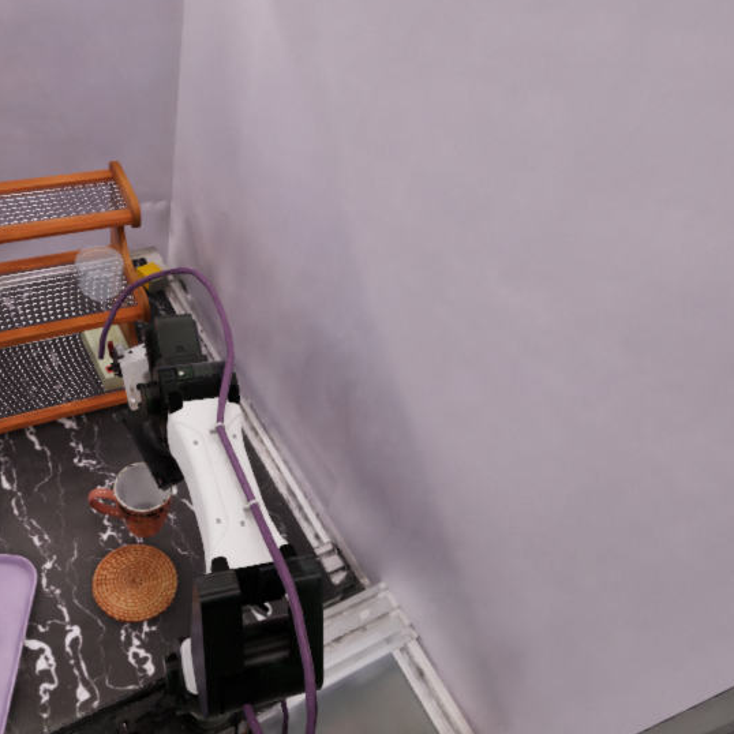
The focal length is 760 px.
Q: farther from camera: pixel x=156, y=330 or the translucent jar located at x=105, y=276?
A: translucent jar located at x=105, y=276
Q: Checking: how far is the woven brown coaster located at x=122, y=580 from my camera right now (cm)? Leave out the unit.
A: 96.0
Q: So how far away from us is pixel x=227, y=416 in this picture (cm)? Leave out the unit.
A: 65.2
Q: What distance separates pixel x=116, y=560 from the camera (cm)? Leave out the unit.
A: 97.5
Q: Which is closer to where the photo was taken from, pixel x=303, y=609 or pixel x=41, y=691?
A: pixel x=303, y=609
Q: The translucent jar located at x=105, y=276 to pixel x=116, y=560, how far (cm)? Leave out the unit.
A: 38.1
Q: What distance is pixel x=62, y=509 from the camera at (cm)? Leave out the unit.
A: 100.8
